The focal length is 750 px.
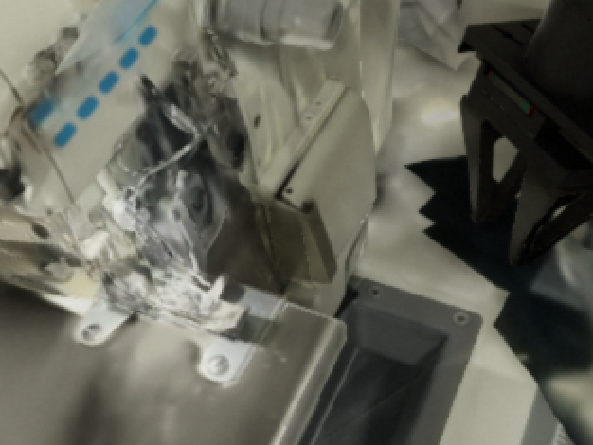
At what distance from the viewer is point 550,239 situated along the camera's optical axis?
383mm

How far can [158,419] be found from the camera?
244mm

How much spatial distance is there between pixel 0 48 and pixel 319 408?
0.874 feet

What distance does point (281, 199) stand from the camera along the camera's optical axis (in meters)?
0.29

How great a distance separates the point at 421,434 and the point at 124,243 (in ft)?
0.55

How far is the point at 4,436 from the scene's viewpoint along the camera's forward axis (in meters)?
0.24

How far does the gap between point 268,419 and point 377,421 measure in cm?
20.0

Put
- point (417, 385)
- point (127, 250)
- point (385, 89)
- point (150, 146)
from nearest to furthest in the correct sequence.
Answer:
point (150, 146) < point (127, 250) < point (417, 385) < point (385, 89)

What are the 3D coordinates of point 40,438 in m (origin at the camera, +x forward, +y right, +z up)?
(0.241, -0.085, -0.072)

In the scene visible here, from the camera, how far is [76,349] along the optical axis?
263mm

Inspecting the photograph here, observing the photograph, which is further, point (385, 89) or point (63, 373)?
point (385, 89)

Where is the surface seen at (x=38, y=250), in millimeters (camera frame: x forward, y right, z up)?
(279, -99, -11)

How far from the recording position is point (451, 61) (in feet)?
1.72

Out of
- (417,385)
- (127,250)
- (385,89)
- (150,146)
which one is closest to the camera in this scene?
(150,146)

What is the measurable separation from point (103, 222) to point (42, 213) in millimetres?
51

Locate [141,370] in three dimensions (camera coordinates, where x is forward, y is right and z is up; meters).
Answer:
(0.256, -0.054, -0.051)

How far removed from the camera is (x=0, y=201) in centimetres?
18.5

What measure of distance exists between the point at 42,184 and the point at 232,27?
0.265 ft

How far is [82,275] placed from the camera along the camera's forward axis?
258mm

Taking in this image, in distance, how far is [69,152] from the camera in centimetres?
20.1

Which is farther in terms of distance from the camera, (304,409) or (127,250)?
(127,250)

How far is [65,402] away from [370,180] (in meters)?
0.18
